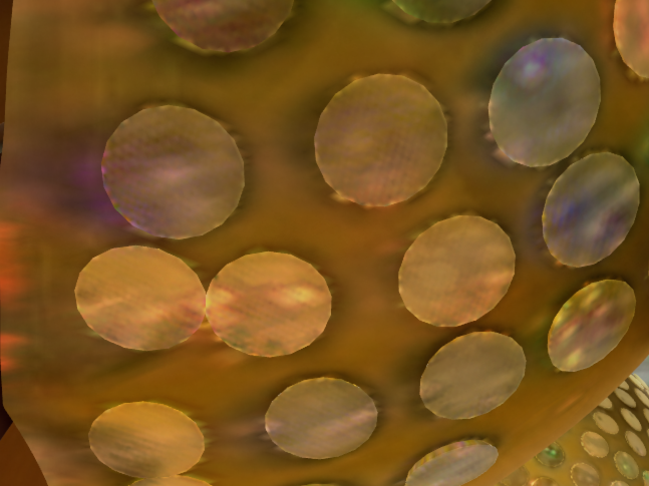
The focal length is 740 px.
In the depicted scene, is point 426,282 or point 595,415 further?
point 595,415

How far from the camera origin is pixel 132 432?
0.215 feet

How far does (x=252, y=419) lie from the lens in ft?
0.215

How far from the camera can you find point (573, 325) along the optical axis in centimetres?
6.5

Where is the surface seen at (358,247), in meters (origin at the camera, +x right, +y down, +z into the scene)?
(0.003, 0.000, 0.058)

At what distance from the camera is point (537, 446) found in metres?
0.084

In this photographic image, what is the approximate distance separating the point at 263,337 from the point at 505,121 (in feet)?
0.084

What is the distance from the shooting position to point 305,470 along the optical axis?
2.77 inches

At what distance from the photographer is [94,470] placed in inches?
2.73

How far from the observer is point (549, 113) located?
0.056 meters

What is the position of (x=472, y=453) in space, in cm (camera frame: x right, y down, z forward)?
(1.5, 2.1, 7.2)

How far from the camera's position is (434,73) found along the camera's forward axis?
5.3 centimetres

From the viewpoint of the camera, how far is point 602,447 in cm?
26.4

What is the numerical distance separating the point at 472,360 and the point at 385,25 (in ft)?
0.098

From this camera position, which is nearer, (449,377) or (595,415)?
(449,377)

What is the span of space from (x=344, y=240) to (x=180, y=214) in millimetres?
13

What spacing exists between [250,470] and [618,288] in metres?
0.038

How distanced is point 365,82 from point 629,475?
25.2 cm

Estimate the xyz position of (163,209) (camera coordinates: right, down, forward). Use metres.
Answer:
(-0.012, -0.002, 0.054)

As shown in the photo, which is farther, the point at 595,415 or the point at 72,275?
the point at 595,415
